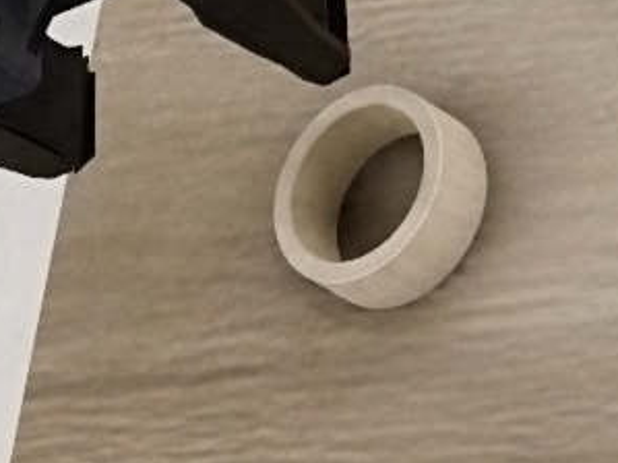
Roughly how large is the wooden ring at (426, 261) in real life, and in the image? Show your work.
Physical size ~ 4.0 cm
Edge pixels: (328, 289), (432, 105)
Size in pixels = sqrt((432 - 328)**2 + (289 - 105)**2) = 211 px
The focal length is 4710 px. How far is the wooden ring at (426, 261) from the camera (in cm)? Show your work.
Depth = focal length * physical size / size in pixels = 4710 * 4.0 / 211 = 89.3 cm
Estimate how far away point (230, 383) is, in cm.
92.8
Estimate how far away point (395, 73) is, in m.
0.928
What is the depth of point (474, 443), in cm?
88.2
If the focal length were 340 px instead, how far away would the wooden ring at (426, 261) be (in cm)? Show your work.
Depth = focal length * physical size / size in pixels = 340 * 4.0 / 211 = 6.4 cm
